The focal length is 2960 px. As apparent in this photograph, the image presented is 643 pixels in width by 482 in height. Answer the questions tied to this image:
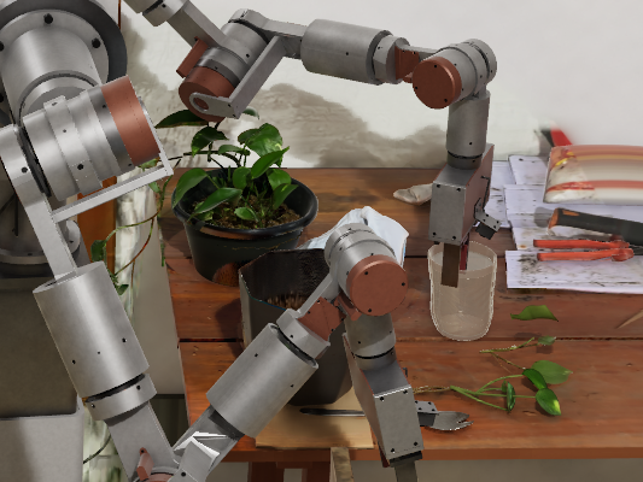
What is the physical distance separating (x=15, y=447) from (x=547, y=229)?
979mm

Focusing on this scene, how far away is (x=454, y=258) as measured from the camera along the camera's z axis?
3.882 m

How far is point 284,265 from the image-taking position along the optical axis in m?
3.841

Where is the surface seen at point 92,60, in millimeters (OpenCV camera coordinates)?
(-253, -199, 3264)

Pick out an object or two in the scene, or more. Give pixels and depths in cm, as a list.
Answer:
- potted plant (262, 197): 410.4 cm
- silver utensil (444, 423): 376.4 cm
- stained white sheet (519, 237): 424.2 cm

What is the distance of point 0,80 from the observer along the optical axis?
129.72 inches

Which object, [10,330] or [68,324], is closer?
[68,324]

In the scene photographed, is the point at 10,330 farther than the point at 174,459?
Yes

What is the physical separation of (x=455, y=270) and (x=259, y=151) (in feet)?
1.158

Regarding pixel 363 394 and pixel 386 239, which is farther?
pixel 386 239

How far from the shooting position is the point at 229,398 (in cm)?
318.0

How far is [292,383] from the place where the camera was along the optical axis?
318.2 centimetres

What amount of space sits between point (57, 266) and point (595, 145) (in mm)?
1508

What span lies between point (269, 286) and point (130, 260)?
19.79 inches

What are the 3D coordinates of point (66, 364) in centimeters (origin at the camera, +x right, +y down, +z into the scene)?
(-26.9, 13.1, 313.2)

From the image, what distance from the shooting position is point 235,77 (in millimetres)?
3861

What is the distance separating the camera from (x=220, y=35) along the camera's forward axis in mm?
3875

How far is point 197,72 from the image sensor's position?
3.858 m
